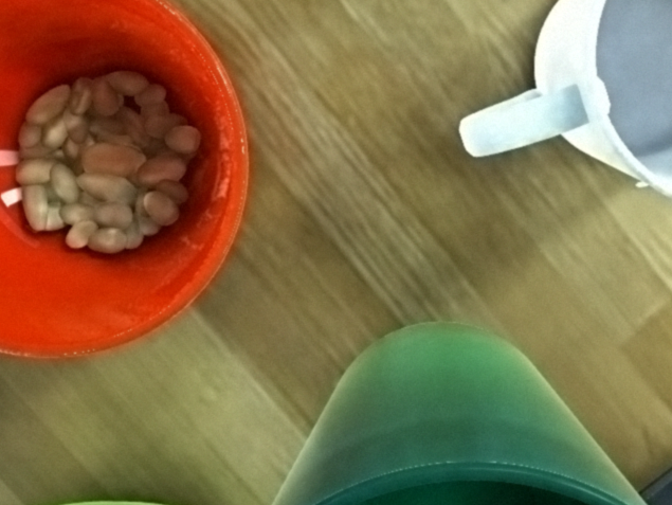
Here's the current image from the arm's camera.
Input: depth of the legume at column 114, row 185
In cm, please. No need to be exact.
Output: 24 centimetres, roughly.
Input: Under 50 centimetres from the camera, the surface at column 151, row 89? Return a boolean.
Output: true
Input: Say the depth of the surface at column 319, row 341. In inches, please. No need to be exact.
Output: It's 10 inches away.
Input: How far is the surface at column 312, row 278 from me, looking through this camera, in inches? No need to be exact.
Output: 10 inches, roughly.
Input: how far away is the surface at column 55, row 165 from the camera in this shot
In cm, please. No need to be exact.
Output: The surface at column 55, row 165 sits about 24 centimetres away.
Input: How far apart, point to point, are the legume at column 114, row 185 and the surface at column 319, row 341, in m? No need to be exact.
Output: Best guess: 0.09 metres.
